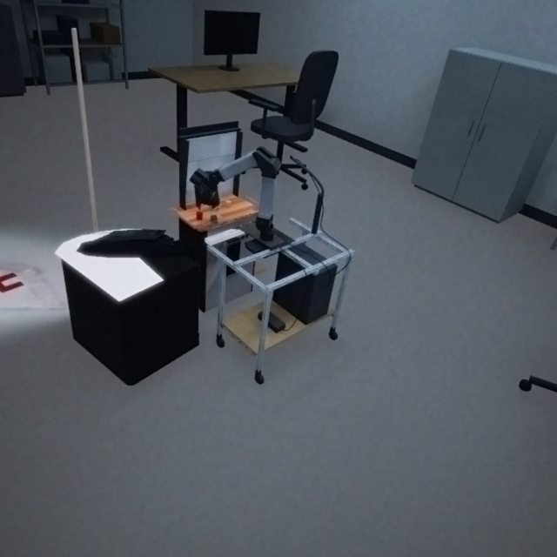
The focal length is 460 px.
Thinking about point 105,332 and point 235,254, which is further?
point 235,254

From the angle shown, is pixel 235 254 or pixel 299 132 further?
pixel 299 132

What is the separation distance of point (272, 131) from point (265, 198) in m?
1.93

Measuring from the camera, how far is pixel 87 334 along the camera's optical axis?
2.13 m

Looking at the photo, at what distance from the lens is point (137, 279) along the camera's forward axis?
189.4 cm

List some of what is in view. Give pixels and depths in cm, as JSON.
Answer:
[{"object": "black box", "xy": [130, 298], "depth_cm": 180.8}]

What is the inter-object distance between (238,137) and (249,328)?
0.97 m

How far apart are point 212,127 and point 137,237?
656 mm

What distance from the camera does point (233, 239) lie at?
85.89 inches

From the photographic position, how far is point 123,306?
1.81 meters

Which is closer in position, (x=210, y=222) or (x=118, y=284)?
(x=118, y=284)

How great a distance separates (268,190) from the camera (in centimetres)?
199.3

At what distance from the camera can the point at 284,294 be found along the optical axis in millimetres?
2323

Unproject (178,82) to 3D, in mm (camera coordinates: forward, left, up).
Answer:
(3738, 804, 1583)

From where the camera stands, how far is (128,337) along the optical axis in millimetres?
1905

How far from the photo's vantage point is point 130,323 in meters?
1.87

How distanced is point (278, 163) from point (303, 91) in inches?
71.24

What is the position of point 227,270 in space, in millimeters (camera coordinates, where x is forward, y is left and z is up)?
(2482, 273, 44)
